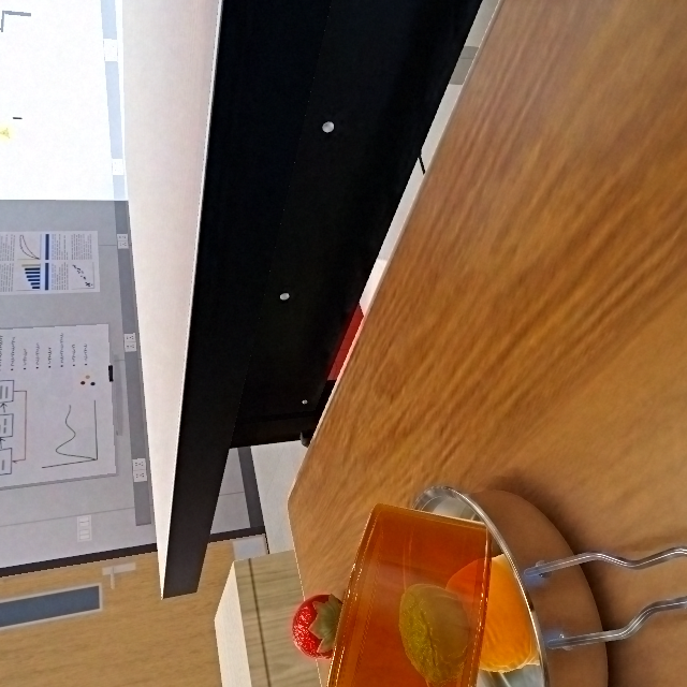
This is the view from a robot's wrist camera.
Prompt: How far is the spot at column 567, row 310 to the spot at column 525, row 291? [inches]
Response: 0.9 inches

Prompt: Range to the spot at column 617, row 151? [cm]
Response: 17.5 centimetres

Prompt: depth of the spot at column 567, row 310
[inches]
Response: 7.8 inches

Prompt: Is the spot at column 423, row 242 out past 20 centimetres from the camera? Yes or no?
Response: yes

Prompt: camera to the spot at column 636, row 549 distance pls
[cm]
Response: 17.8 centimetres

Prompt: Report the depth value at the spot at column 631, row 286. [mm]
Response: 173 millimetres

